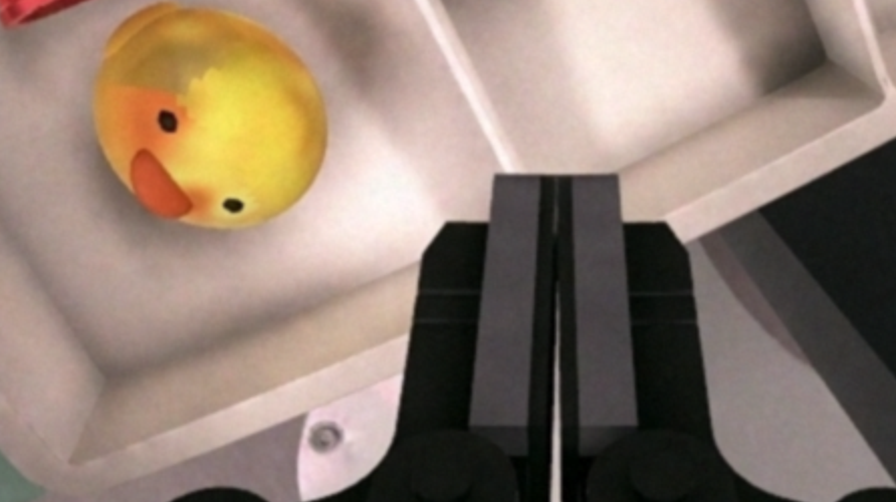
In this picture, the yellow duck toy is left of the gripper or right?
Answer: Left
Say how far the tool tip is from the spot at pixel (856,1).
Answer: Around 79 millimetres
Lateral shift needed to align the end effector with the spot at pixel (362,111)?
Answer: Left 34 millimetres
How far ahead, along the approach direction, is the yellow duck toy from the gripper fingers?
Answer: Around 41 millimetres
